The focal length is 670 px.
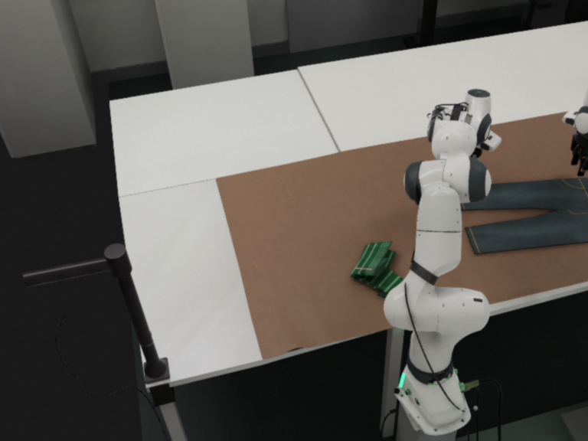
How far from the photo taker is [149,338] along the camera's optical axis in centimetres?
170.2

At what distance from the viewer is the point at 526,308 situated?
2.833 metres

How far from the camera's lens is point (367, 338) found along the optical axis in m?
2.768

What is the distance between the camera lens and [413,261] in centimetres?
162.4

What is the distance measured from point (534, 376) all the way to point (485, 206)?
82.4 cm

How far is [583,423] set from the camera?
7.905ft

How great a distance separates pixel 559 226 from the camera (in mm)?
2127

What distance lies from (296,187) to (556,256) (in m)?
0.887

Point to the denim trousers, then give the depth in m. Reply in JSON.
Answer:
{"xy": [570, 197], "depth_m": 2.223}

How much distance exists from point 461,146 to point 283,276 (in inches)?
26.98

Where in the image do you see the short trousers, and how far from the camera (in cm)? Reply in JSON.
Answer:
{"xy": [376, 272], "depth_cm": 195.3}

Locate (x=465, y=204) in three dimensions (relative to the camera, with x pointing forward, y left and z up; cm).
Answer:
(222.2, -57.9, 5.3)

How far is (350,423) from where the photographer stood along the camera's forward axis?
249.4 cm

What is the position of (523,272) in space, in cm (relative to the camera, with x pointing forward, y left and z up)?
(200.1, -69.9, -16.0)

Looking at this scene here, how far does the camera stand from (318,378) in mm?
2642

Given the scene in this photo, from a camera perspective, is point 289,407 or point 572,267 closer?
point 572,267

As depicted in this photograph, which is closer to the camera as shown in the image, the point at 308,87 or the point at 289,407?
the point at 289,407

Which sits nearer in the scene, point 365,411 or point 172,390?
point 172,390

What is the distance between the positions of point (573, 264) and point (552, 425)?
76.2 cm
